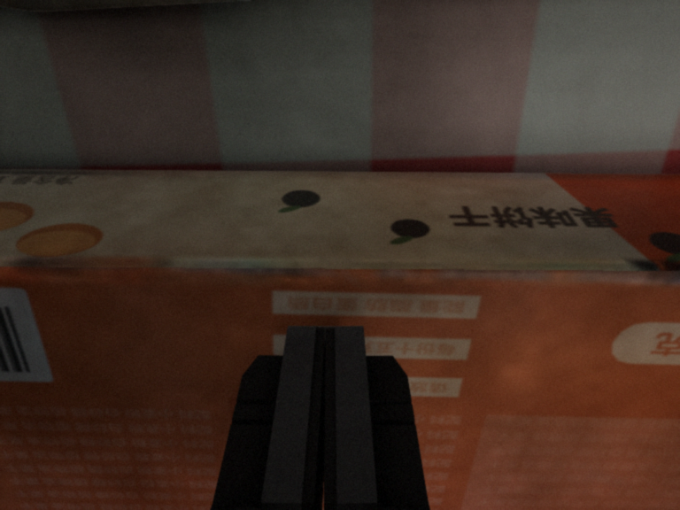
> am i right that point (647, 494) is further from camera than point (213, 297)
Yes.
> I'm wondering how far point (428, 425) is from point (551, 465). Answer in a sentence.
The actual distance between point (551, 465) and point (428, 425) is close to 3.7 cm.
> So how far away from us is point (356, 328) in this picture? Answer in a sentence.
The camera is separated from point (356, 328) by 9.8 cm.
> Depth of point (428, 425) from the viewer? Answer in a sentence.
The range from the camera to point (428, 425) is 14.0 cm.
> Point (181, 476): how much farther than point (241, 405)? Answer in a sentence.
Compared with point (241, 405), point (181, 476) is farther from the lens by 6.3 cm.
> camera to point (551, 465) distance pls
Answer in a sentence.
From where the picture was taken, point (551, 465) is about 14.8 cm away.
